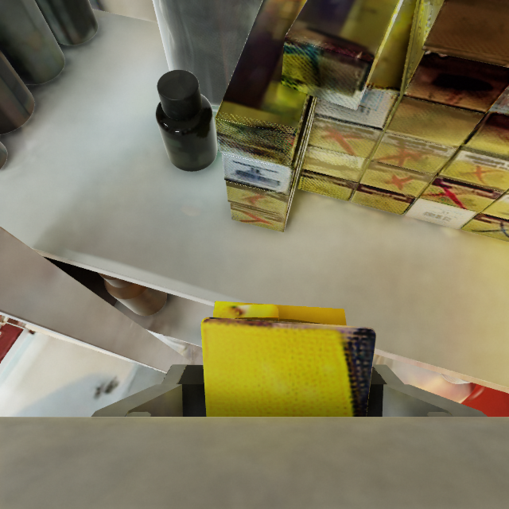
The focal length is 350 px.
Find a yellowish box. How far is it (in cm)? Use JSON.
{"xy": [362, 145], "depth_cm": 24.7}
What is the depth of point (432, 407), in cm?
8.7
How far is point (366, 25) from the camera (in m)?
0.183
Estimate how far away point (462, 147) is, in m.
0.227
